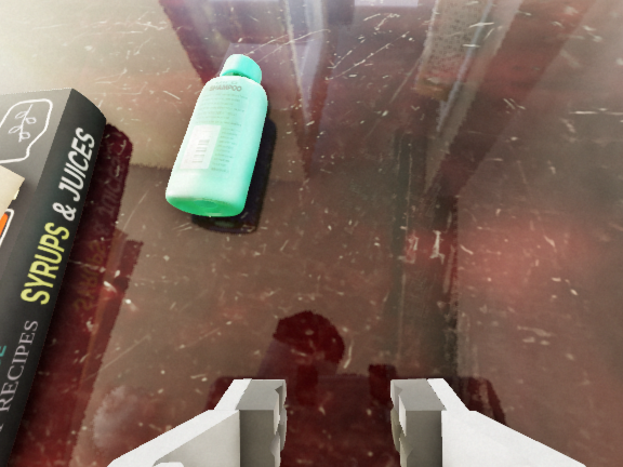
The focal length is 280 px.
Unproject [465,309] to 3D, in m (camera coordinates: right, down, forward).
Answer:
(0.070, 0.034, 0.124)

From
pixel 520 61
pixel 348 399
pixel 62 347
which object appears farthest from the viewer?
pixel 520 61

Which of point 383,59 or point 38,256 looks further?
point 383,59

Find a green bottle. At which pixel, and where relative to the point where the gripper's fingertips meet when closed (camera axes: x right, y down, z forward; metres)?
[224,173], offset (-0.050, -0.079, 0.053)

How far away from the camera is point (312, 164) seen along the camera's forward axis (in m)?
0.16

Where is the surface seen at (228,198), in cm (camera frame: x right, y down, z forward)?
(-3.9, -1.7, 13.6)

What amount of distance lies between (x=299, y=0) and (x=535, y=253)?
0.24 m

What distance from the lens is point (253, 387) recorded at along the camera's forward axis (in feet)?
0.25

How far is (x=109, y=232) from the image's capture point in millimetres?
160

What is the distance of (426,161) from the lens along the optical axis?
15.5 cm

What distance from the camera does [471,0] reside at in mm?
203

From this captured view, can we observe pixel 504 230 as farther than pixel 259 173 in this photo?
No

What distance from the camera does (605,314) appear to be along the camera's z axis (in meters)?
0.12

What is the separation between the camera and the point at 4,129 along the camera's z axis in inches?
6.31

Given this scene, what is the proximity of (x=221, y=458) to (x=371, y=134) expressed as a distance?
0.16 meters

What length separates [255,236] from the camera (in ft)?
0.49

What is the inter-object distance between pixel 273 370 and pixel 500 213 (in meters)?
0.13

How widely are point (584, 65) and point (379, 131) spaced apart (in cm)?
13.8
